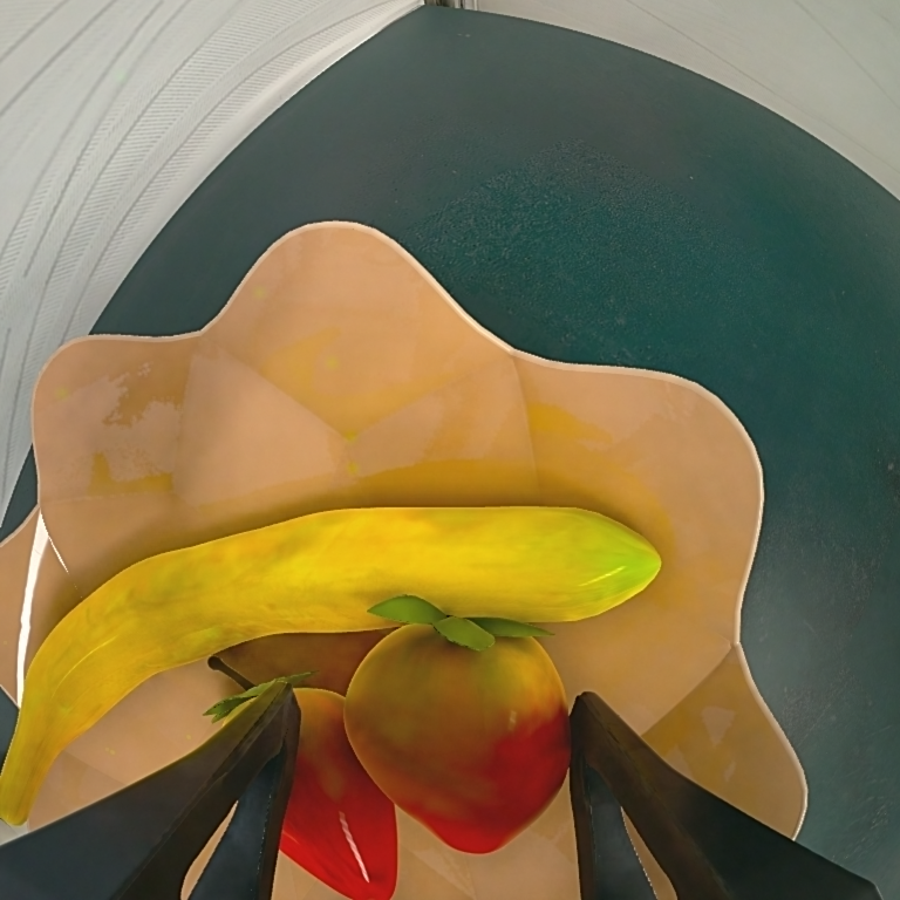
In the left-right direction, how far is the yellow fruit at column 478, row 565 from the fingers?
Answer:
Right 0.4 in.
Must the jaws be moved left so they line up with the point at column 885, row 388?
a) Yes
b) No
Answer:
b)
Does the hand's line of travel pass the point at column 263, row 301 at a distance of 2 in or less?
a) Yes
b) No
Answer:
b)
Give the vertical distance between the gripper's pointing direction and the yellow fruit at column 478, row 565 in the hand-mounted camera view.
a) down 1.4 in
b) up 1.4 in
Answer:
b)
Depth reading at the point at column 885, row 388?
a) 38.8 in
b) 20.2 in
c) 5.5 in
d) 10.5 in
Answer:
c)
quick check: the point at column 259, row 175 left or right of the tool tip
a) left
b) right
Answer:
a)
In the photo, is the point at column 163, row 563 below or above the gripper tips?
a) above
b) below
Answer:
a)
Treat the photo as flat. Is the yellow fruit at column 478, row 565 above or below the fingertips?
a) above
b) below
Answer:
a)
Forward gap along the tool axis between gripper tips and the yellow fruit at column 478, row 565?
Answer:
0.4 in.
